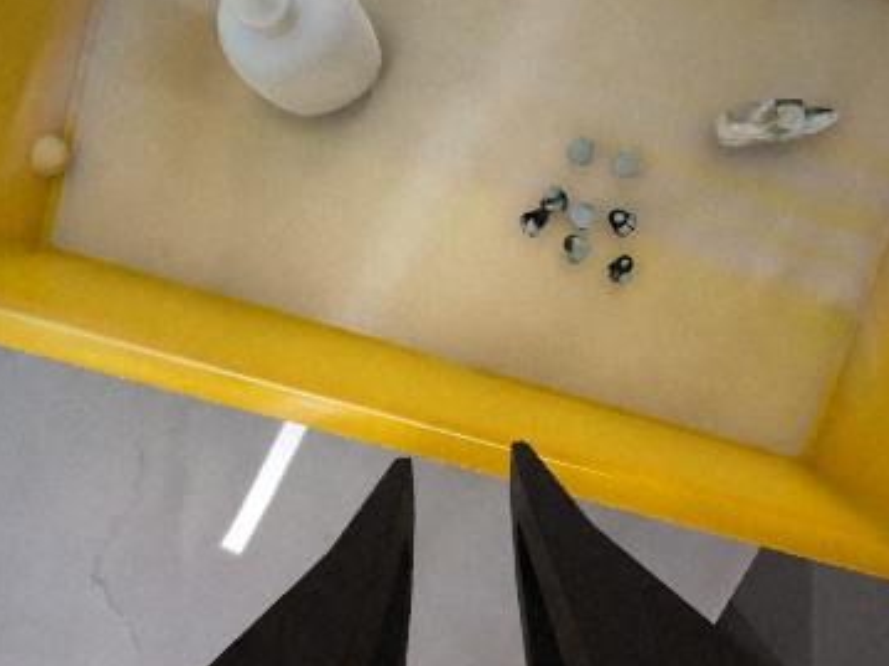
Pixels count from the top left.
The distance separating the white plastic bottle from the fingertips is thirteen centimetres.
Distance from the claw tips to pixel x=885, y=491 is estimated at nineteen centimetres.
